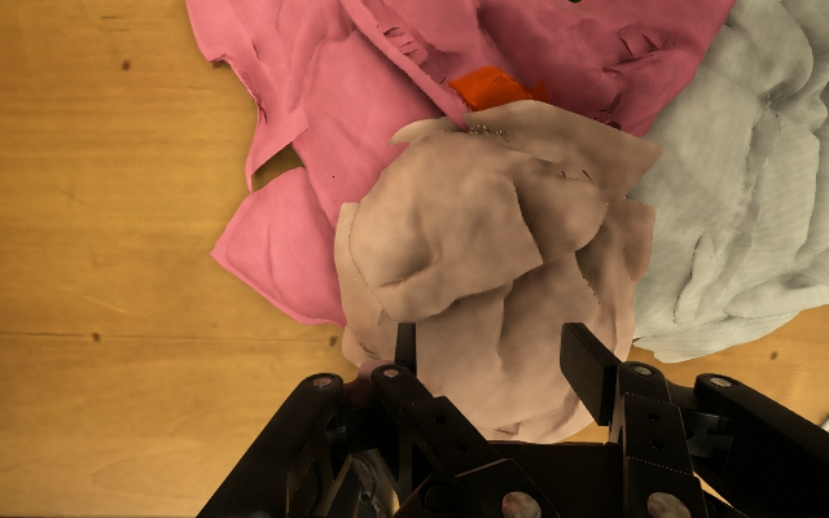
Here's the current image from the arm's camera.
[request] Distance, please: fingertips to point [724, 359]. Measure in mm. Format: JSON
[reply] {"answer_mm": 210}
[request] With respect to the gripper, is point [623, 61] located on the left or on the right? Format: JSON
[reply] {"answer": "right"}
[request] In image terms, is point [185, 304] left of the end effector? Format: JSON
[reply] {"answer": true}
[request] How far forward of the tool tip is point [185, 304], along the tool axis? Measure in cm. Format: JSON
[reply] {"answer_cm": 8.9}
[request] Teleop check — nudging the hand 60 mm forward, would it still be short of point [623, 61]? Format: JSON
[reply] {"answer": false}
